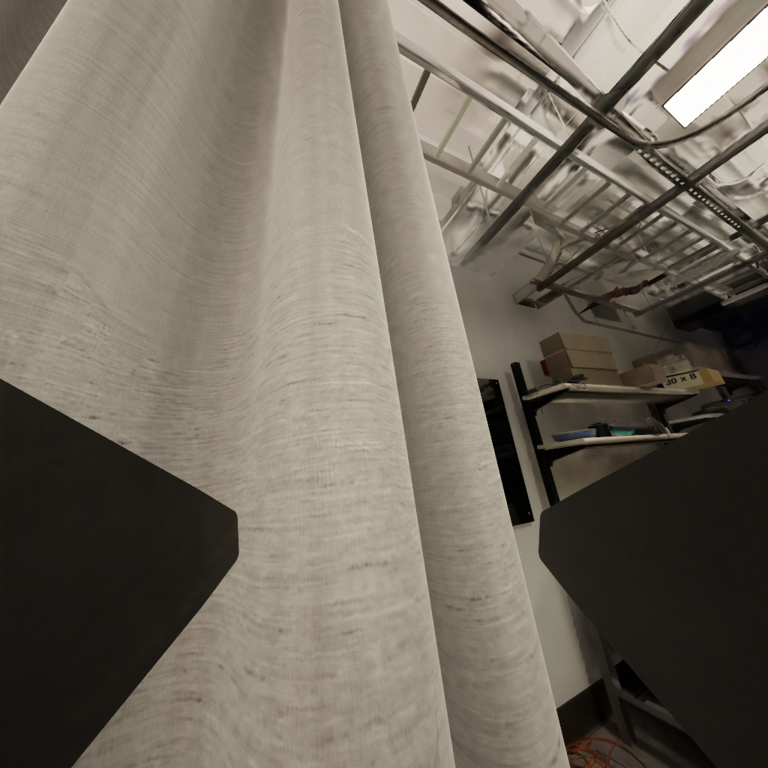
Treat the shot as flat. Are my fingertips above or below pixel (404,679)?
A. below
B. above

B.

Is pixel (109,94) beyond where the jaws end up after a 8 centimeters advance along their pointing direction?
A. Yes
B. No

A.

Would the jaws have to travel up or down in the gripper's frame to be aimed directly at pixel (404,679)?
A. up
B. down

B.

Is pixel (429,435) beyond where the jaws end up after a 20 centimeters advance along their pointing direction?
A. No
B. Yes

A.

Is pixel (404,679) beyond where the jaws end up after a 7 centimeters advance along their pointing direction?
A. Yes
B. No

B.

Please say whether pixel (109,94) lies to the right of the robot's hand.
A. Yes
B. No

B.

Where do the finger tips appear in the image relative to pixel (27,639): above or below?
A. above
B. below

A.

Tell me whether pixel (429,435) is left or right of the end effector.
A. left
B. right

B.

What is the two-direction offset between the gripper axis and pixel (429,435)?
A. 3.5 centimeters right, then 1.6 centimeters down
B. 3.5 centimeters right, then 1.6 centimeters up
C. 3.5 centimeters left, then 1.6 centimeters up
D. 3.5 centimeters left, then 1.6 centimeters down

A.

